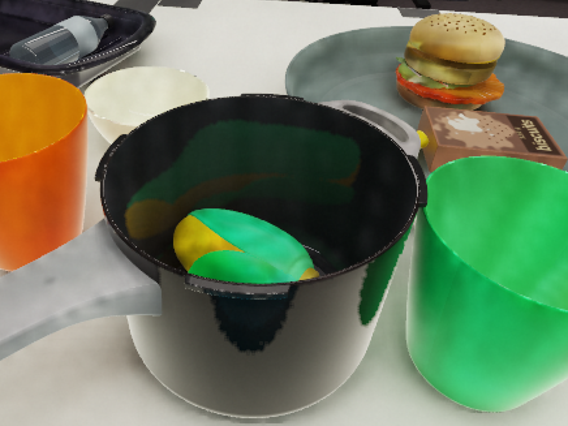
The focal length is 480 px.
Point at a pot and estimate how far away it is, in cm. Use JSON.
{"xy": [159, 177], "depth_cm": 22.4}
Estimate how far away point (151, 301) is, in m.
0.149
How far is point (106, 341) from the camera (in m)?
0.214
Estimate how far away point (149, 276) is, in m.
0.147
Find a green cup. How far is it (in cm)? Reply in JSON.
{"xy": [500, 224], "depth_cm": 20.8}
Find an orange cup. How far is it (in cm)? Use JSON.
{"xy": [22, 162], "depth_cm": 19.0}
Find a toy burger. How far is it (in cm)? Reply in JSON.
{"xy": [447, 80], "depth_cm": 35.3}
